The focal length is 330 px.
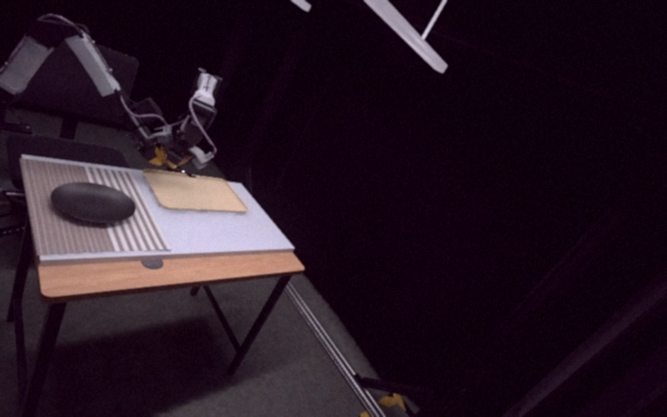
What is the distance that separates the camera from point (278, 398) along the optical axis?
156.0 cm

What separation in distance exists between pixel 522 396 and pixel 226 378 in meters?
1.413

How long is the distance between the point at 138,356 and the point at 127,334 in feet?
0.418

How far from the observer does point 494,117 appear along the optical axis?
1.664 m

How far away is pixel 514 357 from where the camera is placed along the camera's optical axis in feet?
5.177

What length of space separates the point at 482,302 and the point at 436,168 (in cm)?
75.5

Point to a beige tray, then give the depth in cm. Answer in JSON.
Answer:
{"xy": [178, 193], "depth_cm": 128.4}

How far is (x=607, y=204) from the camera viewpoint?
4.572 ft

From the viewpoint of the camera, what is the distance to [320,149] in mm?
2453

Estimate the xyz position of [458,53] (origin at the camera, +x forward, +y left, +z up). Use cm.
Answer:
(180.6, -69.1, 86.0)

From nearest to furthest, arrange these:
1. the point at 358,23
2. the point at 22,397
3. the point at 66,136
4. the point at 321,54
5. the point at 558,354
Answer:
the point at 22,397
the point at 558,354
the point at 66,136
the point at 358,23
the point at 321,54

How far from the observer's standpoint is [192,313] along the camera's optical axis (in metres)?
1.725

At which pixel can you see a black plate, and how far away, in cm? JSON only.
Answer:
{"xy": [99, 201], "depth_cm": 100.6}

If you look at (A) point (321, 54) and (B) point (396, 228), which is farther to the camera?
(A) point (321, 54)

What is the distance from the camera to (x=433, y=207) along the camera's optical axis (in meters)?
1.844

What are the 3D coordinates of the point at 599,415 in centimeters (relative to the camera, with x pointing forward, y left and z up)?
(95.5, -78.1, -60.8)

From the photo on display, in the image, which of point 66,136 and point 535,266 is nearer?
point 535,266

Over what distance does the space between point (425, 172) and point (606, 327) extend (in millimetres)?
1071

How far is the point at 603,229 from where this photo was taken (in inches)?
45.56
